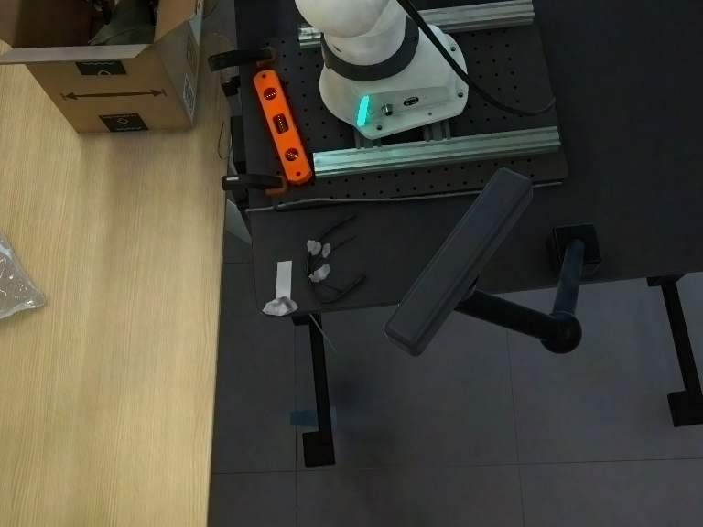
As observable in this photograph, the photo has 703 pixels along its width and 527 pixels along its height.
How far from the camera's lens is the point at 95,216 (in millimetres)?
1397

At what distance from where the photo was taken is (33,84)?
1480mm

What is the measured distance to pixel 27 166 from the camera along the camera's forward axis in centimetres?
143.0

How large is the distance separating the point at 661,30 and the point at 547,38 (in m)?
0.183

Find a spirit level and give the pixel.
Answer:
[298, 170]

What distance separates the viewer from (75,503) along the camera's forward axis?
1250mm

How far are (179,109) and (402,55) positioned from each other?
436mm

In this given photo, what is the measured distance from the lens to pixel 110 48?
1171 millimetres

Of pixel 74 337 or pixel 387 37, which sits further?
pixel 74 337

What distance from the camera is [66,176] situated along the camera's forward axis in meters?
1.422

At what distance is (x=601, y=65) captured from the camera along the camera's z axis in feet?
4.314

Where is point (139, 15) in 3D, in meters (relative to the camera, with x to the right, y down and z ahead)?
(-0.355, -0.416, 1.383)

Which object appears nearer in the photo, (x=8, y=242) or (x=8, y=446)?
(x=8, y=446)

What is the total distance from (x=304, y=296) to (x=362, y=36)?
0.385 meters

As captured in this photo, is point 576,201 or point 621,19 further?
point 621,19

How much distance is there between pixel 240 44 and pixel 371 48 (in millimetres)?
358

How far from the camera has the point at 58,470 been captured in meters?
1.266

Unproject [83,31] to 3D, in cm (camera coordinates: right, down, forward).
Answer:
(-47.7, -41.4, 147.1)
